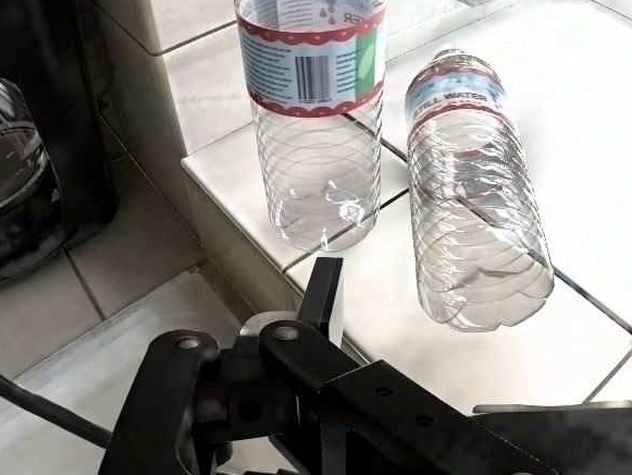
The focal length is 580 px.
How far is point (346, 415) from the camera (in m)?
0.085
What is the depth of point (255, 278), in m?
0.353
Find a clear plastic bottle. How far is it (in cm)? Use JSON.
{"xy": [476, 223], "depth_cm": 24.5}
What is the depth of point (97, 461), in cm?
40.3
